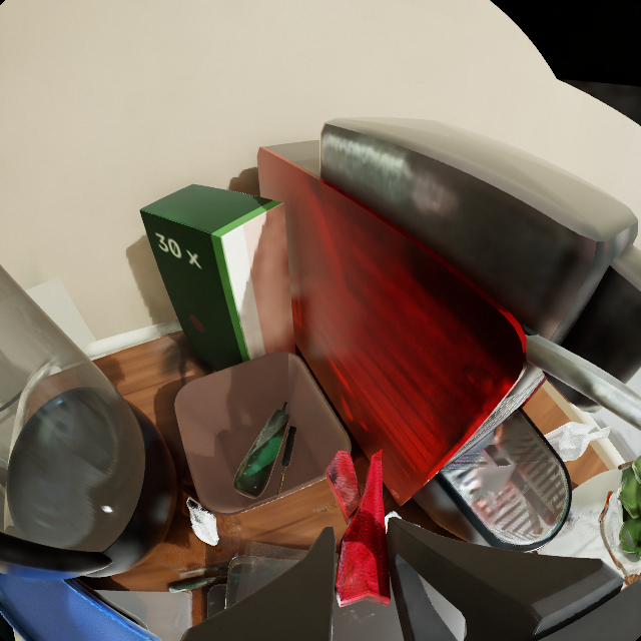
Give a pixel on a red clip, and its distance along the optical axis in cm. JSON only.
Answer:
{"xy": [370, 576], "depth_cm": 7.2}

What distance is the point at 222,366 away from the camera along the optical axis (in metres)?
0.270

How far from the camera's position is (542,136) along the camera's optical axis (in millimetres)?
335

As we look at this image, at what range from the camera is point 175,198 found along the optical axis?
7.91 inches

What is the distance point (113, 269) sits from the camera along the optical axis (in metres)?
0.268

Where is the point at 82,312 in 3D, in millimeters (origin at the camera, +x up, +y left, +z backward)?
(9, 270, -280)

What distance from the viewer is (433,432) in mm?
130

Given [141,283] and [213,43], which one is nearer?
[213,43]

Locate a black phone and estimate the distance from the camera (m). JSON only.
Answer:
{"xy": [233, 587], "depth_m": 0.132}

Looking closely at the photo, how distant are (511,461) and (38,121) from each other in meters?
0.445

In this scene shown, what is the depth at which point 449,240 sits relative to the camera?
3.71 inches

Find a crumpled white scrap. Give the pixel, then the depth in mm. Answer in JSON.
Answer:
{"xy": [201, 522], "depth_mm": 177}

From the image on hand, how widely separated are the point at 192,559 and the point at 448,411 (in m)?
0.202

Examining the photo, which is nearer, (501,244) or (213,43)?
(501,244)

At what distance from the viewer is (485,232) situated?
80 mm

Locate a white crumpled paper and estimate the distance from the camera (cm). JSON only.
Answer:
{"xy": [575, 433], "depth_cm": 16.5}

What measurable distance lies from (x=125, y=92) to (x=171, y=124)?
0.053m

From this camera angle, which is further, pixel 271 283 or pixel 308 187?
pixel 271 283

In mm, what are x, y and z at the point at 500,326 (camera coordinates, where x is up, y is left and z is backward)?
(-2, -52, -80)

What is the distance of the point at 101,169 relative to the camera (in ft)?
0.660

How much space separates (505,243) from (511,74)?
394 mm
